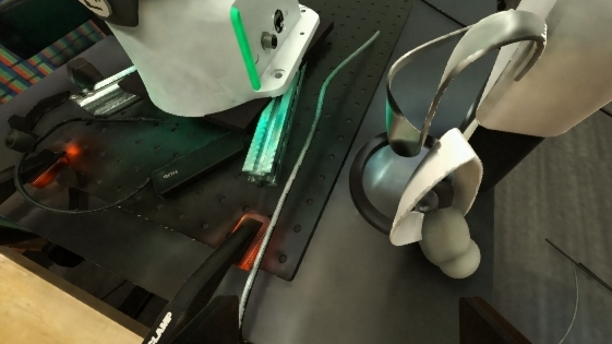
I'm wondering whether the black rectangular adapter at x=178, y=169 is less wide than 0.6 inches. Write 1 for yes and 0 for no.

0

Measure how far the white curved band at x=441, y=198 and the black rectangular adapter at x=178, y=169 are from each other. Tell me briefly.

Close to 8.9 inches.

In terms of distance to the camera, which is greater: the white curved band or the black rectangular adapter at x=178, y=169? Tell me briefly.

The black rectangular adapter is more distant.

